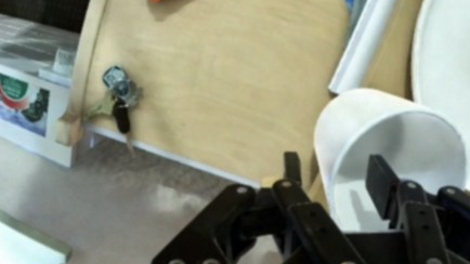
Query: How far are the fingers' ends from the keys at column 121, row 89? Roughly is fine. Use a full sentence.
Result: Measured at the fingertips, my distance to the keys at column 121, row 89 is 21 centimeters.
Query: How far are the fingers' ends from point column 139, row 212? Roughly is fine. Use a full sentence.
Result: Measured at the fingertips, my distance to point column 139, row 212 is 31 centimeters.
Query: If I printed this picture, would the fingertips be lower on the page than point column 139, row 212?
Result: No.
